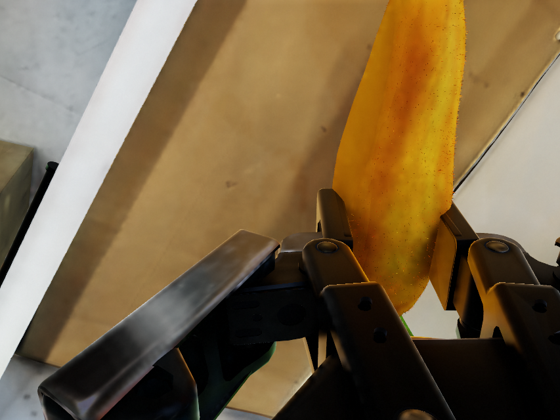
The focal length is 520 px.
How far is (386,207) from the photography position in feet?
0.47

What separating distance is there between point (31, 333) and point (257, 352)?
162 millimetres

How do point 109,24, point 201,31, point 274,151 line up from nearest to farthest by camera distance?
point 201,31, point 274,151, point 109,24

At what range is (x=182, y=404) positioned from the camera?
7.8cm

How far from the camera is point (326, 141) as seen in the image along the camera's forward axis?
220mm

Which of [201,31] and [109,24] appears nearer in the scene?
[201,31]

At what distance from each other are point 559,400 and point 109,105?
11.0 cm

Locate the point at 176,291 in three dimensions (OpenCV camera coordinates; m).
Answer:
(-0.020, 0.016, 0.101)

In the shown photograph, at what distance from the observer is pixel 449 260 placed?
0.14m

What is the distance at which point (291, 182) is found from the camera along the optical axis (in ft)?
0.74

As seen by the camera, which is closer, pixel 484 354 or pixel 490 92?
pixel 484 354

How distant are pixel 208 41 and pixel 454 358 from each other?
14.5 centimetres

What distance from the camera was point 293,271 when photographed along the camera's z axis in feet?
0.41

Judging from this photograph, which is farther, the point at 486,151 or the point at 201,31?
the point at 486,151

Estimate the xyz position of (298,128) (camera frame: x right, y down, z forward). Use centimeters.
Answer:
(0.8, -3.4, 21.5)

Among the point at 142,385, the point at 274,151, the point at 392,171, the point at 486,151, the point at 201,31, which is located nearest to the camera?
the point at 142,385

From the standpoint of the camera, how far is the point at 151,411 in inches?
3.02

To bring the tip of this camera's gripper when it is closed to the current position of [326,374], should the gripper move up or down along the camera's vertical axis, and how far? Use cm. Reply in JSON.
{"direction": "down", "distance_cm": 2.6}

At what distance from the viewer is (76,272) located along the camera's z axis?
9.11 inches

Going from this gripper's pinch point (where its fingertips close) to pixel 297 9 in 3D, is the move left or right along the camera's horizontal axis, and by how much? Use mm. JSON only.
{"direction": "left", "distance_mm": 26}

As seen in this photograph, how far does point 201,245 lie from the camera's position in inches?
9.27

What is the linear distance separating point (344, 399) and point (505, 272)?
5.2 cm

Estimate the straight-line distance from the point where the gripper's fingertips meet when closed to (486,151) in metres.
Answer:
0.10

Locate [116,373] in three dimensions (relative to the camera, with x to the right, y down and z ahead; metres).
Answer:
(-0.026, 0.026, 0.081)

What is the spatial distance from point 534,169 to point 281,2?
0.12 m

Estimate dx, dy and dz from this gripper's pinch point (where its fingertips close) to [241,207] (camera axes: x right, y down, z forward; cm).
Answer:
(-4.9, -0.3, 6.0)

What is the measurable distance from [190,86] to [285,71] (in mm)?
37
